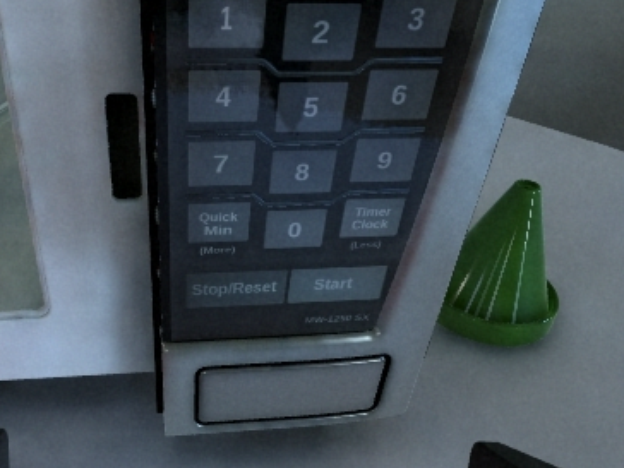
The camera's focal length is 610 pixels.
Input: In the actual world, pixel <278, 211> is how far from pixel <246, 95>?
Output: I'd say 3 centimetres.
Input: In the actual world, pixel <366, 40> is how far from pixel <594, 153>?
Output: I'd say 43 centimetres.
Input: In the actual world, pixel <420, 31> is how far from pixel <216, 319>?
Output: I'd say 9 centimetres.
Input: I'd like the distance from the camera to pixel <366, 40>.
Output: Somewhere near 14 centimetres.
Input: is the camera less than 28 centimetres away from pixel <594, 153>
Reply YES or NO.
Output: NO
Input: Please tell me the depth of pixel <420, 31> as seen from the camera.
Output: I'd estimate 15 centimetres.
